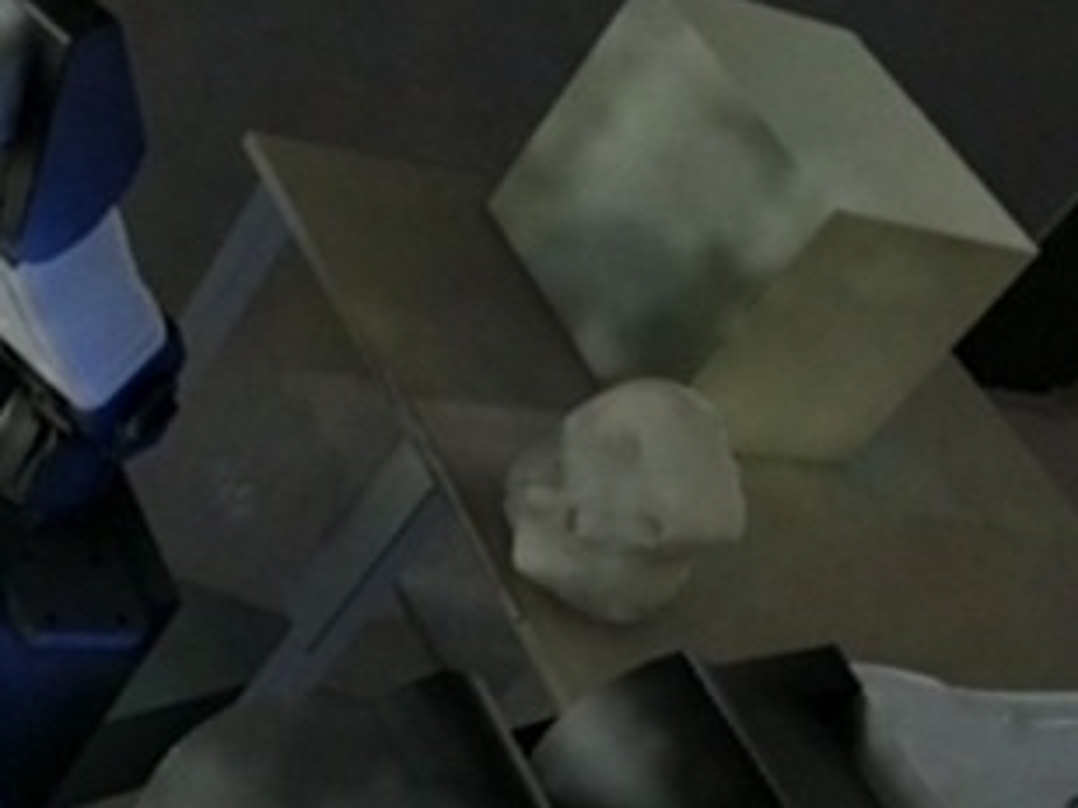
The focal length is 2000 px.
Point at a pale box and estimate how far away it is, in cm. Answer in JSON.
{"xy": [768, 197], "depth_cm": 138.7}
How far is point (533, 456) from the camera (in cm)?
130.6
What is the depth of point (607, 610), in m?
1.286
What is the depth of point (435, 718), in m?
0.341
